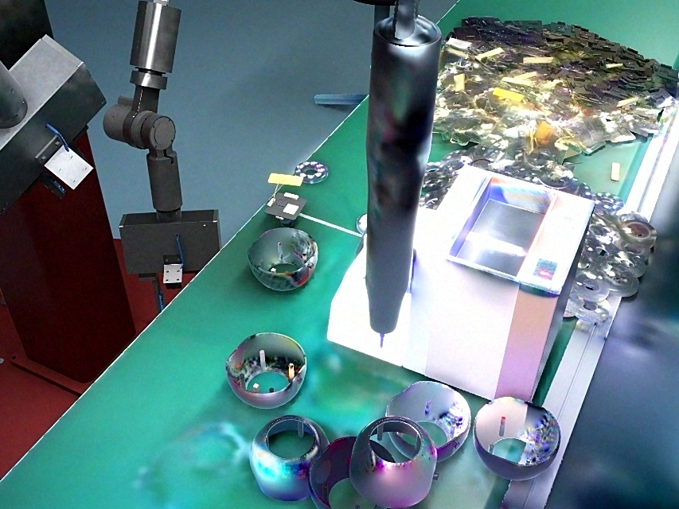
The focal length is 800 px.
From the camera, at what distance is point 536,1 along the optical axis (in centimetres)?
135.6

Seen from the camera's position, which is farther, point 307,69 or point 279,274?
point 307,69

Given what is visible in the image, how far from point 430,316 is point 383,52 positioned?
26.7cm

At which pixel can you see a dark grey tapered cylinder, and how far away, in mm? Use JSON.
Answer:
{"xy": [409, 56], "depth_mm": 503}

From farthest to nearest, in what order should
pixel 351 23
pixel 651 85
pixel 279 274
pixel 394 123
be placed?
1. pixel 351 23
2. pixel 651 85
3. pixel 279 274
4. pixel 394 123

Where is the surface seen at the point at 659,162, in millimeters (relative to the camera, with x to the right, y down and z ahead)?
(410, -118, 1012)

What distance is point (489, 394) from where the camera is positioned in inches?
28.54

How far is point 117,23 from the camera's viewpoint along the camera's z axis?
2.967 metres

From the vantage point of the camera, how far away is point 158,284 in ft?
4.139

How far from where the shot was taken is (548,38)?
1260 millimetres

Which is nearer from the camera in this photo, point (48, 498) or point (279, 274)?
point (48, 498)

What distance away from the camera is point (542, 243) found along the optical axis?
0.658 m

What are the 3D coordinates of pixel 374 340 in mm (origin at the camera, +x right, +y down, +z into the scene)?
(33, 81, 751)

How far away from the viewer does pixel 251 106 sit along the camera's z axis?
2.563m

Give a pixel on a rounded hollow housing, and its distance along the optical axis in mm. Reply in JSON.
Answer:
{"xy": [390, 486], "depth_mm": 600}

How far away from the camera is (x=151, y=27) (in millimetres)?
1118

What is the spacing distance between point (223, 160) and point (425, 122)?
1856 millimetres

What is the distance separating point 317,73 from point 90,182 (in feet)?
5.453

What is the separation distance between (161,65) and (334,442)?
682 millimetres
